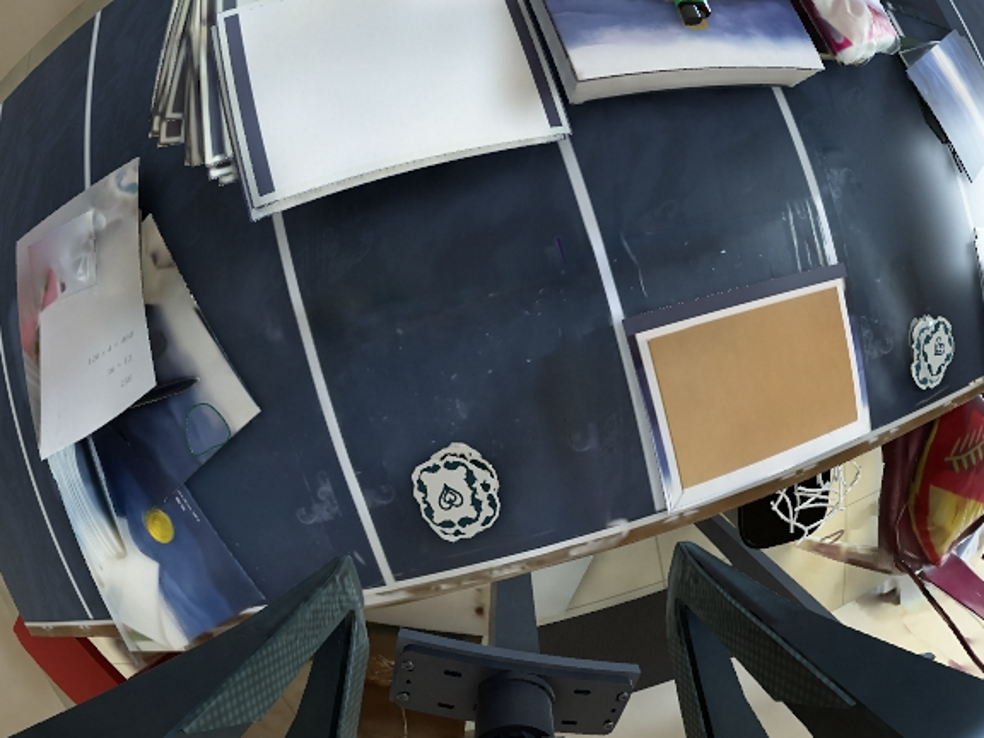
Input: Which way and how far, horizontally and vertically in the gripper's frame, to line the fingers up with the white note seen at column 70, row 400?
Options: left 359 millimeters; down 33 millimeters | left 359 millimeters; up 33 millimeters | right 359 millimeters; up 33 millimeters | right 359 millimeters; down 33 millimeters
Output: left 359 millimeters; down 33 millimeters
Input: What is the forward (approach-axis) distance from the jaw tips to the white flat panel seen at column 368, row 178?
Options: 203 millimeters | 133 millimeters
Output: 203 millimeters
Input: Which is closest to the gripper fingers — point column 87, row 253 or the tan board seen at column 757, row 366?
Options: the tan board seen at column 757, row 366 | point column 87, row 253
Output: the tan board seen at column 757, row 366
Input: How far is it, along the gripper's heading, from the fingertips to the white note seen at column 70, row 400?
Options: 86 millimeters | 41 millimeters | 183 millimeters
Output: 183 millimeters
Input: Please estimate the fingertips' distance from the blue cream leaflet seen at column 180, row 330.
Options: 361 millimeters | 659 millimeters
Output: 361 millimeters
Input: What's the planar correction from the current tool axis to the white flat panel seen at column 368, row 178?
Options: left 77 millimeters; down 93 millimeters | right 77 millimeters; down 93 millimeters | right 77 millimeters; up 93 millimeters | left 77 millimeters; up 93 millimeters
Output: left 77 millimeters; up 93 millimeters
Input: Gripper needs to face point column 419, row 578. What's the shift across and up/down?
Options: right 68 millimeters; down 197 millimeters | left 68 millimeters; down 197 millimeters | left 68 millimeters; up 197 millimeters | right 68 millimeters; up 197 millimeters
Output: left 68 millimeters; down 197 millimeters
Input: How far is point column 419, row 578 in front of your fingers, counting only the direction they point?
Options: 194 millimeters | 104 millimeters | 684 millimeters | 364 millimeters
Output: 194 millimeters
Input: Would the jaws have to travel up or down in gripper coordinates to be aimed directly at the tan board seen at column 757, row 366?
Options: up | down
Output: down
